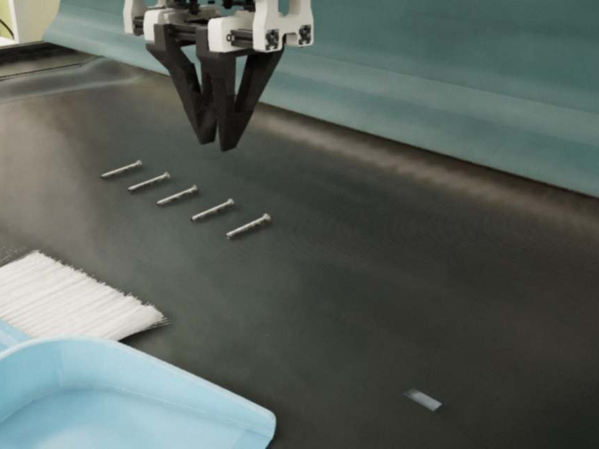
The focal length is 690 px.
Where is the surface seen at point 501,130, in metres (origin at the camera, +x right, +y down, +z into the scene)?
(0.175, -0.081, 0.606)

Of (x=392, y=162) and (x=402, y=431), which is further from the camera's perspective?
(x=392, y=162)

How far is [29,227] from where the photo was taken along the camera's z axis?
0.519 m

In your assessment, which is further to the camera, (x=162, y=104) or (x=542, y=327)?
(x=162, y=104)

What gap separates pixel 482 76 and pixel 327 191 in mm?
175

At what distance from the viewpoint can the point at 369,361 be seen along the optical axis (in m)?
0.382

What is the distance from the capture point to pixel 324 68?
73.6 centimetres

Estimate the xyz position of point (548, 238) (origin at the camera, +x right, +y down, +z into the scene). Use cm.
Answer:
(18.6, 1.1, 52.6)

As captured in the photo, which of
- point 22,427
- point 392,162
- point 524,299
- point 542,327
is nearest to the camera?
point 22,427

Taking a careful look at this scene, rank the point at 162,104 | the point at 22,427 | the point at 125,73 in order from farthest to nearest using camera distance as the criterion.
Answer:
the point at 125,73
the point at 162,104
the point at 22,427

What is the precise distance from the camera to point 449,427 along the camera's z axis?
13.25 inches

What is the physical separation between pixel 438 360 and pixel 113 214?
0.943 ft

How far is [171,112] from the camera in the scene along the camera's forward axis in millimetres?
800

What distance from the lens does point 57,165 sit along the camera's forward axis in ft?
2.091

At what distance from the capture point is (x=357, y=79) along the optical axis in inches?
27.91

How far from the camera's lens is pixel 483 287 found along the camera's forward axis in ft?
1.502

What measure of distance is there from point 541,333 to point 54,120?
572 millimetres

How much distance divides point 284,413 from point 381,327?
9.6 centimetres

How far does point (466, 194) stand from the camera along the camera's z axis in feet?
1.968

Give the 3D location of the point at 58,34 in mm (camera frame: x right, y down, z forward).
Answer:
(-361, -286, 1029)

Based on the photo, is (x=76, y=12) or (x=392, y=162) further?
(x=76, y=12)

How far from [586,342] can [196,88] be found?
1.008ft
